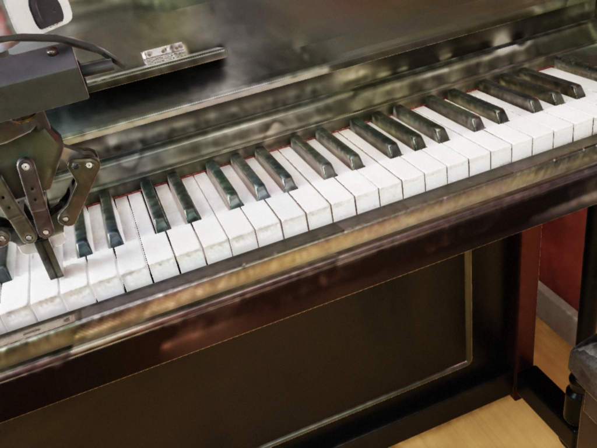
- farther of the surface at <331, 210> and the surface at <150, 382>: The surface at <150, 382>
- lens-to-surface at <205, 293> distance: 52.1 cm
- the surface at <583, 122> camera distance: 61.3 cm
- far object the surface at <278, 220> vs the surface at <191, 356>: The surface at <191, 356>
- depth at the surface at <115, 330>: 50.4 cm
